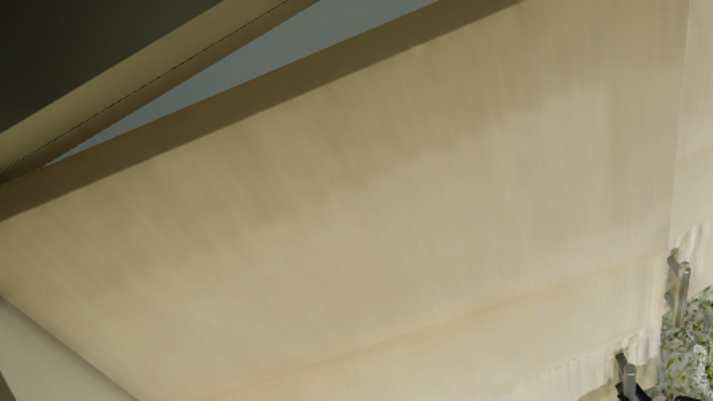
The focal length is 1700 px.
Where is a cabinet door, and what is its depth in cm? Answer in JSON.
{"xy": [479, 258], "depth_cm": 118.6}
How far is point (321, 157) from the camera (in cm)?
91.4
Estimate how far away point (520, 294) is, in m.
1.312
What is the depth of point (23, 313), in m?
0.949
